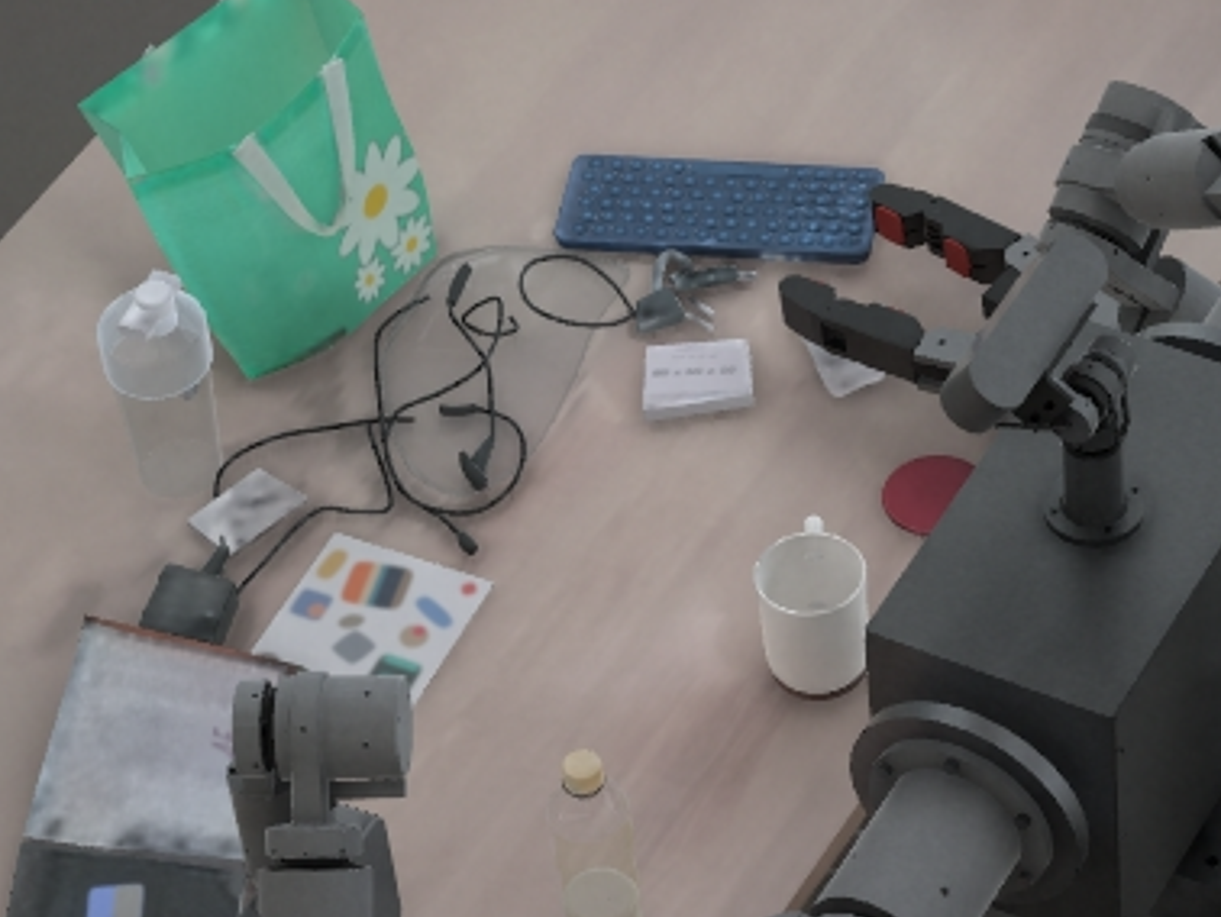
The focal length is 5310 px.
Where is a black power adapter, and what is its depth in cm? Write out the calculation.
Location: (179, 602)
Opposite edges: (158, 580), (238, 598)
Size in pixels = sqrt((238 - 158)^2 + (598 - 580)^2) = 82 px
Physical size: about 6.8 cm
Distance from the camera = focal length * physical size / size in pixels = 5310 * 6.8 / 82 = 440.3 cm
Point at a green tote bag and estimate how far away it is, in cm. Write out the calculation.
Location: (250, 92)
Opposite edges: (191, 22), (374, 309)
Size in pixels = sqrt((374 - 191)^2 + (309 - 22)^2) = 340 px
Physical size: about 28.8 cm
Distance from the camera = focal length * physical size / size in pixels = 5310 * 28.8 / 340 = 449.8 cm
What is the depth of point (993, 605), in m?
3.441
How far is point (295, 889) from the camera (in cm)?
332.5
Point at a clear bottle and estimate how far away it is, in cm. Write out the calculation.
Location: (599, 886)
Opposite edges: (555, 872), (636, 862)
Size in pixels = sqrt((636 - 555)^2 + (872 - 862)^2) = 82 px
Physical size: about 5.9 cm
Distance from the camera = focal length * physical size / size in pixels = 5310 * 5.9 / 82 = 382.1 cm
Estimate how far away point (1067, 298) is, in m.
3.412
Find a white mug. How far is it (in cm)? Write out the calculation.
Location: (818, 663)
Opposite edges: (805, 520), (817, 700)
Size in pixels = sqrt((817 - 805)^2 + (700 - 520)^2) = 180 px
Physical size: about 14.1 cm
Distance from the camera = focal length * physical size / size in pixels = 5310 * 14.1 / 180 = 415.9 cm
